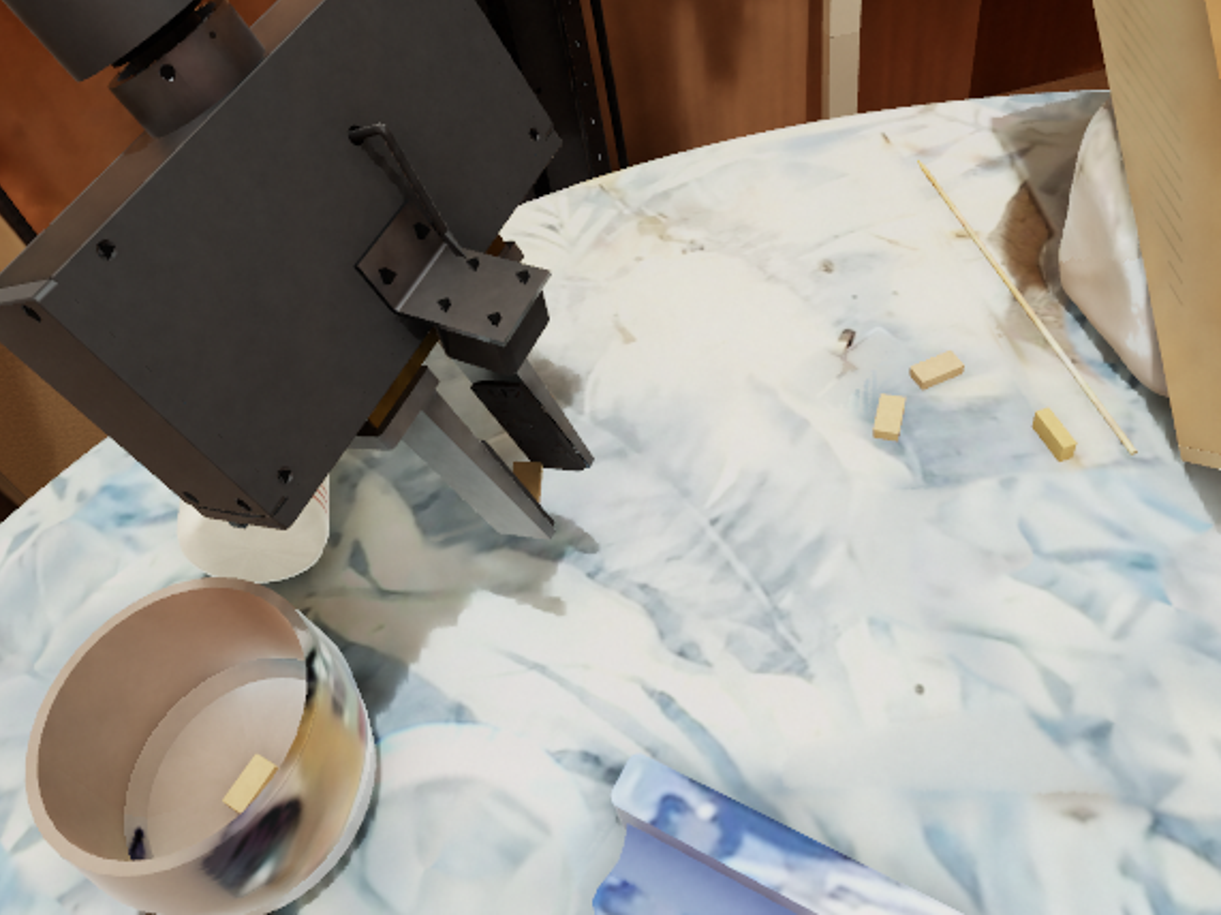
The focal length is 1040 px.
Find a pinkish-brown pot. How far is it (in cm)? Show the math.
Position in the image: (120, 772)
Opposite edges: (79, 647), (333, 865)
Apparent size = √((333 - 79)² + (865 - 647)²) = 335 px
Real size ≈ 11.4 cm
Distance from the camera = focal length · real size / apparent size = 1040 · 11.4 / 335 = 35.4 cm
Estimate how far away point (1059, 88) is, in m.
1.017
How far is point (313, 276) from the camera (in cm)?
26.6
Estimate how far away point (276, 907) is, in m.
0.350
